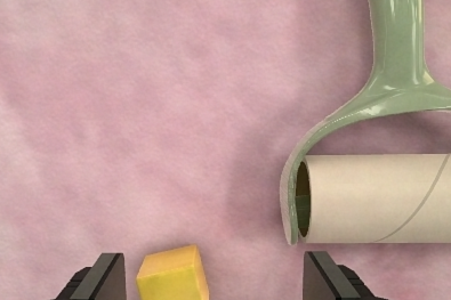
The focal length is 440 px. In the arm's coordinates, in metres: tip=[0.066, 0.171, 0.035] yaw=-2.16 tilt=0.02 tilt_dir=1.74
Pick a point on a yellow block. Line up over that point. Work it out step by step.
Yellow block: at (172, 296)
Where the gripper would land: (215, 204)
Gap right in the image ≈ -0.022 m
Gap up in the image ≈ -0.039 m
Image right, in the arm's axes = (cos(yaw), sin(yaw)) = (cos(-2.16), sin(-2.16)) = (-0.556, -0.831)
Image up, in the arm's axes = (-sin(yaw), cos(yaw)) = (0.831, -0.556)
Move = gap right × image right + gap up × image up = -0.022 × (-0.556, -0.831) + (-0.039) × (0.831, -0.556) = (-0.020, 0.040) m
Target = tip + move = (0.066, 0.171) + (-0.020, 0.040) = (0.046, 0.211) m
Distance to move = √((-0.020)² + 0.040²) = 0.045 m
Lined up before the move (within 0.02 m)? 0.045 ≥ 0.02, so no
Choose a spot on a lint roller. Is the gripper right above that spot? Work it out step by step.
Lint roller: at (397, 45)
Where the gripper would land: (215, 204)
Gap right in the image ≈ 0.081 m
Gap up in the image ≈ 0.083 m
Image right, in the arm's axes = (cos(yaw), sin(yaw)) = (cos(-2.16), sin(-2.16)) = (-0.556, -0.831)
Image up, in the arm's axes = (-sin(yaw), cos(yaw)) = (0.831, -0.556)
Move = gap right × image right + gap up × image up = 0.081 × (-0.556, -0.831) + 0.083 × (0.831, -0.556) = (0.024, -0.113) m
Target = tip + move = (0.066, 0.171) + (0.024, -0.113) = (0.090, 0.058) m
Distance to move = √(0.024² + (-0.113)²) = 0.116 m
Lined up (within 0.02 m)? 0.116 ≥ 0.02, so no
